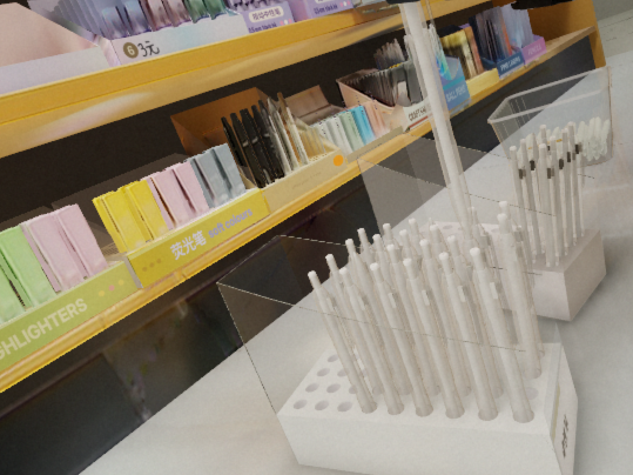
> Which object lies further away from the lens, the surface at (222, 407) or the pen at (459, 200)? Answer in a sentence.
Depth comparison of the surface at (222, 407) and the pen at (459, 200): the farther is the surface at (222, 407).
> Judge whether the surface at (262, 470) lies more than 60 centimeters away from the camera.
No
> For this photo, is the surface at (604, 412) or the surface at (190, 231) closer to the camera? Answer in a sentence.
Between the surface at (604, 412) and the surface at (190, 231), the one more in the foreground is the surface at (604, 412).
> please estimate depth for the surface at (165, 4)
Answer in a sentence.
Seen from the camera, the surface at (165, 4) lies at a depth of 54.6 centimeters.
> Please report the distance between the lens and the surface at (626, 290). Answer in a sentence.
From where the picture was taken, the surface at (626, 290) is about 39.3 centimeters away.
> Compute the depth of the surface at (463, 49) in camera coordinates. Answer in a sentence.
The estimated depth of the surface at (463, 49) from the camera is 95.7 centimeters.
